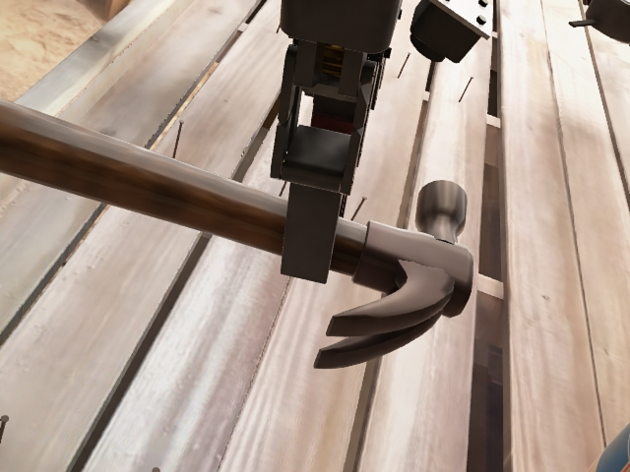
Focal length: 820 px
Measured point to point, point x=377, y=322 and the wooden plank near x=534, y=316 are 0.35 metres apart.
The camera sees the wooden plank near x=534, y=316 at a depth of 0.67 metres.
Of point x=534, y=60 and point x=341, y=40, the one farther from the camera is point x=534, y=60.
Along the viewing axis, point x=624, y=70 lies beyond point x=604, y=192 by 0.36 metres.
